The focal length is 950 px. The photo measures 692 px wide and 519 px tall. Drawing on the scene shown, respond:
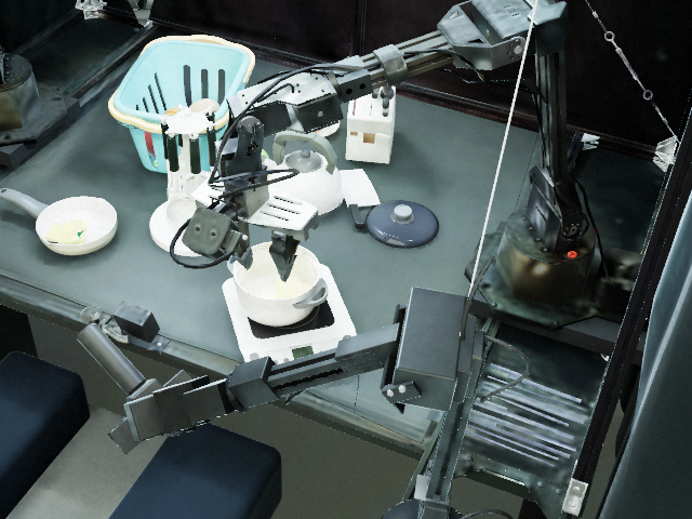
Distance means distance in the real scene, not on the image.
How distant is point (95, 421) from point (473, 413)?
60.1 centimetres

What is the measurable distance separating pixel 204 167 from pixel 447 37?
2.021ft

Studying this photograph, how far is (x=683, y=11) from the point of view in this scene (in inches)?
58.57

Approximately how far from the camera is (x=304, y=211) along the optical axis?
1085 millimetres

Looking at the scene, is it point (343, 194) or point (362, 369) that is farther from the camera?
point (343, 194)

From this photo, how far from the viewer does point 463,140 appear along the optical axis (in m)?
1.672

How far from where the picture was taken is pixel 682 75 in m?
1.551

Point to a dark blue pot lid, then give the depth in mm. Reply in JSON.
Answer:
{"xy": [383, 218], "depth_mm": 1476}

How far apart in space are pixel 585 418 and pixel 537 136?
0.642m

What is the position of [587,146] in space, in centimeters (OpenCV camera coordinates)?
(42.7, -20.0, 166.9)

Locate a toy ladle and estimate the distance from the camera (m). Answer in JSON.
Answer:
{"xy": [177, 207], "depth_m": 1.420}

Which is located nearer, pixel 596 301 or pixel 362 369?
pixel 362 369

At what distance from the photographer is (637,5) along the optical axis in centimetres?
151.2

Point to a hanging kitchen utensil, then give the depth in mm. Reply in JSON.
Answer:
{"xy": [195, 167], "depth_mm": 1346}

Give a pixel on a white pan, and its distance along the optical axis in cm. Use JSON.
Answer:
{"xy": [98, 234], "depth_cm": 143.8}

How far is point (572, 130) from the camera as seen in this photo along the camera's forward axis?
1.675 m

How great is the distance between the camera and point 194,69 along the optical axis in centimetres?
165.1

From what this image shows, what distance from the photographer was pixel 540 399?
123.1 centimetres

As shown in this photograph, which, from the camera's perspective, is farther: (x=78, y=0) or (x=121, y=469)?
(x=78, y=0)

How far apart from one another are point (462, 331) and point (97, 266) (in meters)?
0.785

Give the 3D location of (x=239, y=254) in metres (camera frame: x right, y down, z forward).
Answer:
(-0.131, -0.006, 1.165)
